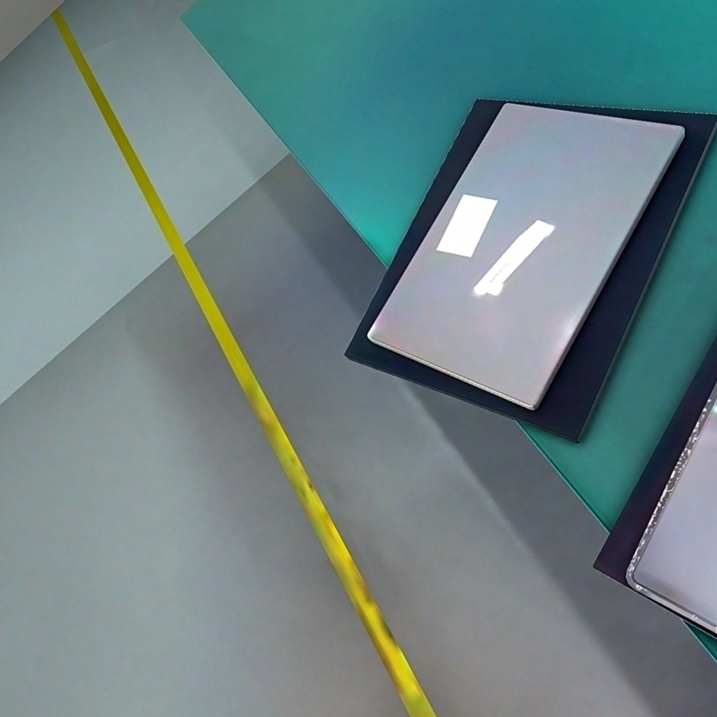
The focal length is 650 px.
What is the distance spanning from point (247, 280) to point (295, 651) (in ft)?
3.684

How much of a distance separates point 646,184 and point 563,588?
885mm

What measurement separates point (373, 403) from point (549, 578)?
0.606 m

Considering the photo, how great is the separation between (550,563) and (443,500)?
0.272 metres

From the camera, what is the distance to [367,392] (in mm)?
1707

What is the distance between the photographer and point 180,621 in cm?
166.8

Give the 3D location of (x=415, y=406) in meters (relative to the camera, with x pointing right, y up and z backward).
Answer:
(0.144, -0.121, -1.627)

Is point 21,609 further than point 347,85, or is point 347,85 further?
point 21,609

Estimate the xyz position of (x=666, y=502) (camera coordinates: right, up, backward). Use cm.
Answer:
(27.7, -13.0, -57.8)

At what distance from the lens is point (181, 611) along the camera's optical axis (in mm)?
1679

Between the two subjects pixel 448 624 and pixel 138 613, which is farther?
pixel 138 613

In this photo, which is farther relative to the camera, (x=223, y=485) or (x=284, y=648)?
(x=223, y=485)

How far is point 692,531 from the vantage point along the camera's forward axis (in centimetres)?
55.9

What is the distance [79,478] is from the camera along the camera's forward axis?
6.718 feet

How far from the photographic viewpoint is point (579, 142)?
2.583 ft

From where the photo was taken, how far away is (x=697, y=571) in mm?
545

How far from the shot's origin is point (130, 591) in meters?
1.779

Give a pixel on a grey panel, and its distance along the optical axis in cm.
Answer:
(565, 170), 78.0 cm
